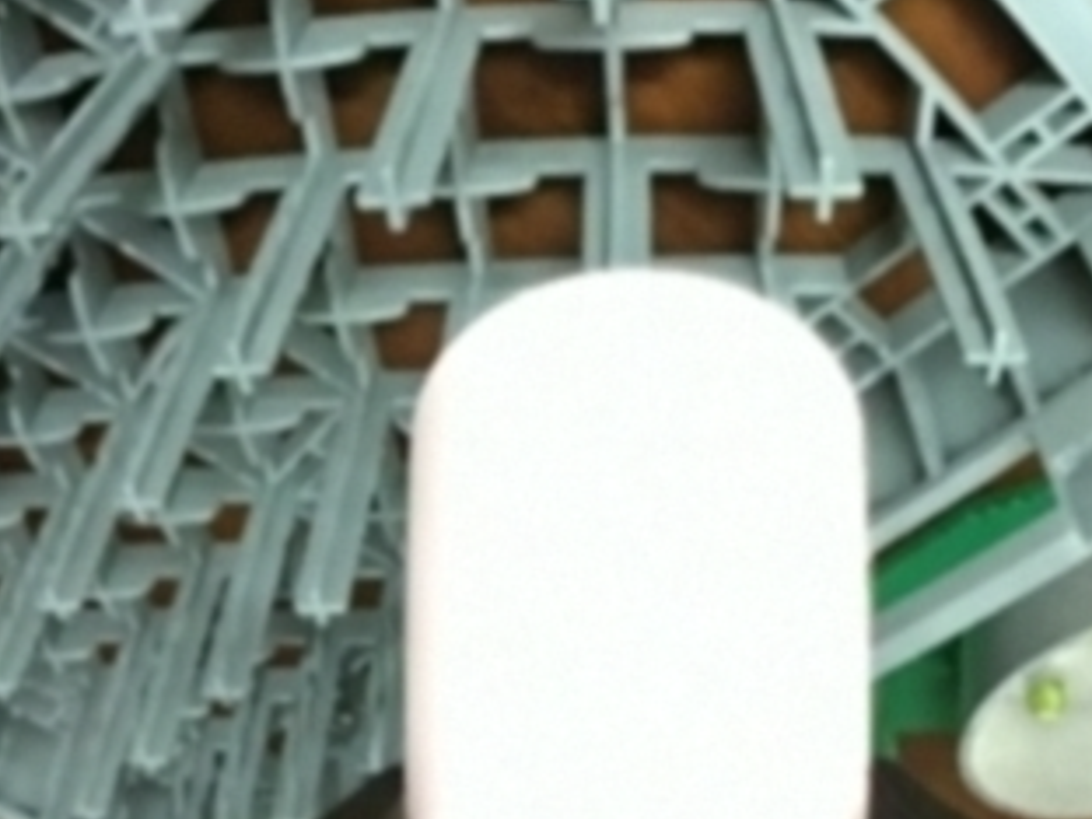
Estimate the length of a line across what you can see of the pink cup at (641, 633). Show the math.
True span ≈ 6.1 cm
Opposite edges: (406, 633), (864, 633)
Span in pixels = 864 − 406 = 458 px
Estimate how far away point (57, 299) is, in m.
0.308
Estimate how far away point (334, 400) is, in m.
0.326
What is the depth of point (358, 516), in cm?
29.4
